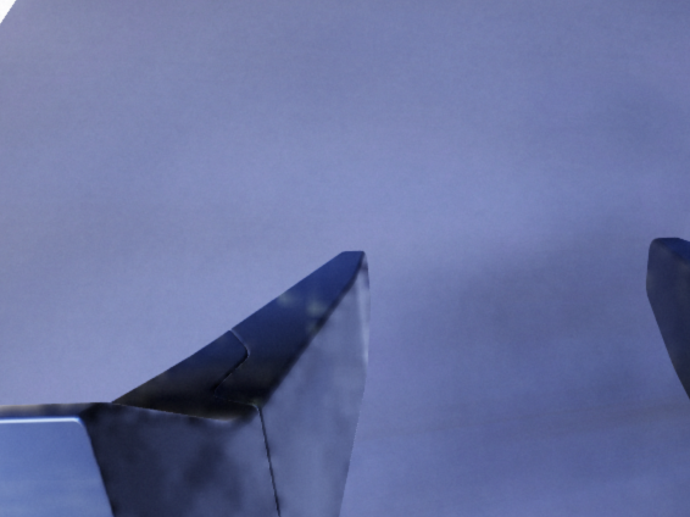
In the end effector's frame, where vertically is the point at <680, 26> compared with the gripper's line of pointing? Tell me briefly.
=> The point at <680, 26> is 0.011 metres up.
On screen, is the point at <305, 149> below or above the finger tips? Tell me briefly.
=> The point at <305, 149> appears above the finger tips in the image.
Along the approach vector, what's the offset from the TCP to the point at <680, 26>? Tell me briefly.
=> 0.265 metres or so.
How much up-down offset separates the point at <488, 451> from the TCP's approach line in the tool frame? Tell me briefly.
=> 0.148 metres down in the tool frame.
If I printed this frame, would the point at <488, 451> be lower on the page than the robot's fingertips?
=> Yes.
